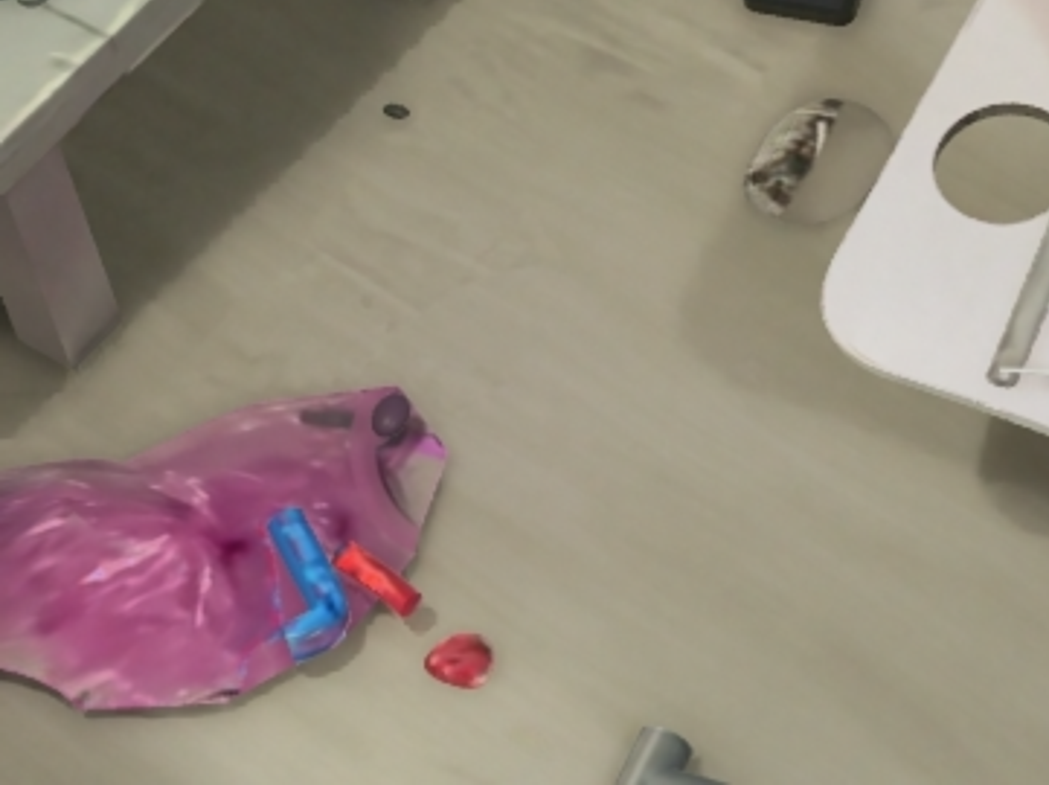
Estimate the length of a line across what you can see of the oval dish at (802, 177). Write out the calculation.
Real size ≈ 10.0 cm
Endpoints: (765, 214), (871, 109)
Apparent size = √((871 − 765)² + (214 − 109)²) = 149 px
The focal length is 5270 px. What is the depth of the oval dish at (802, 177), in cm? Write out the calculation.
Depth = focal length × real size / apparent size = 5270 × 10.0 / 149 = 353.7 cm
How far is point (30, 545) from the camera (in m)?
3.19
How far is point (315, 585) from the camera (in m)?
3.17
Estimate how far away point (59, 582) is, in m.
3.19
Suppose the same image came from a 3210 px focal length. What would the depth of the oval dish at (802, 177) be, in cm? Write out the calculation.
Depth = focal length × real size / apparent size = 3210 × 10.0 / 149 = 215.4 cm
